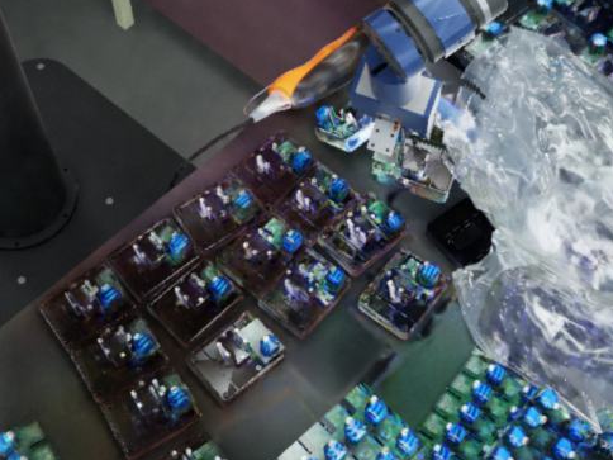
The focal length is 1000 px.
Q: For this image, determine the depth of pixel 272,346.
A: 114.7 centimeters
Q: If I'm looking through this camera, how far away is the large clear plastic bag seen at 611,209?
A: 112.2 centimeters
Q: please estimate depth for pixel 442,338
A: 120.3 centimeters
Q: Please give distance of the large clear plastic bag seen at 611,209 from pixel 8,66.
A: 80.1 centimeters
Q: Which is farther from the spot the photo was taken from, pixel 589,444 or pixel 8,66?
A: pixel 8,66
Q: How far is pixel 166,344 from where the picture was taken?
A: 119.4 centimeters
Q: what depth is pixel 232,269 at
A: 122.7 centimeters
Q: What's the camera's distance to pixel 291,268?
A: 122.9 centimeters
